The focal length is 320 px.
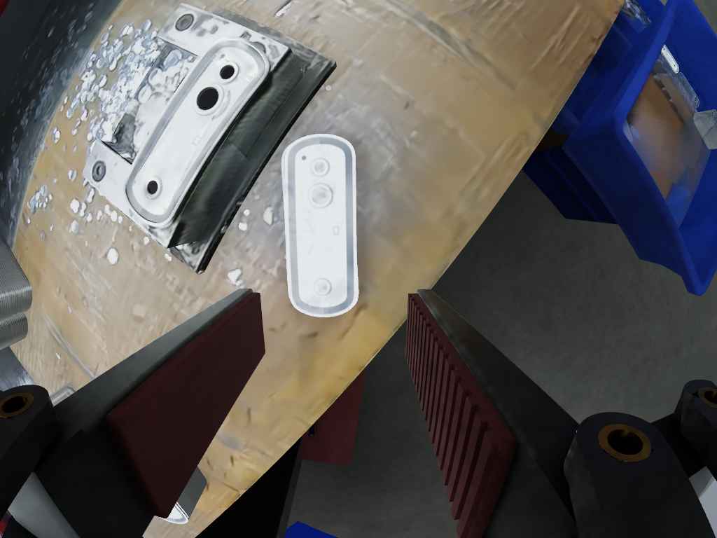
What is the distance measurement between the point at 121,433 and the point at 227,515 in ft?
2.17

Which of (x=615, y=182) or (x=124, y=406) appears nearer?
(x=124, y=406)

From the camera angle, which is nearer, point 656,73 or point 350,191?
point 350,191

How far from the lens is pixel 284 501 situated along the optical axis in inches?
21.21

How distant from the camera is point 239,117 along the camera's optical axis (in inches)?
4.96

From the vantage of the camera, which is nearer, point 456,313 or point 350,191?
point 456,313

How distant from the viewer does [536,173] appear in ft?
2.64

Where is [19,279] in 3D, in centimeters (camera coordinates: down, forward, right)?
(0.9, 17.7, -30.8)

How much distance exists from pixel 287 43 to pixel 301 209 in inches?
3.90

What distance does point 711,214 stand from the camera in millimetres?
363

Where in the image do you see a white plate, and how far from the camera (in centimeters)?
(323, 239), 17.0 centimeters

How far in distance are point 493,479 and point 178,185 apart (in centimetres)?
15.7

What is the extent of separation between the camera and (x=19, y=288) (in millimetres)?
172

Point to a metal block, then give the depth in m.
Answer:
[197,132], 0.125 m

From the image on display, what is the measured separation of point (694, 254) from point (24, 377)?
1.03 metres

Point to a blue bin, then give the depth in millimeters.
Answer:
(697, 235), 386 millimeters

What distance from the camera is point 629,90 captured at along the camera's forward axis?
0.29 metres

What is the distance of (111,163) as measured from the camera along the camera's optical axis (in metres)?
0.13

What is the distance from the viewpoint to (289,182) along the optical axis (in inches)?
6.44

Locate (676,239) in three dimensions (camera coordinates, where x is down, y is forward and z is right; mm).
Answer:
(-45, 323, 488)
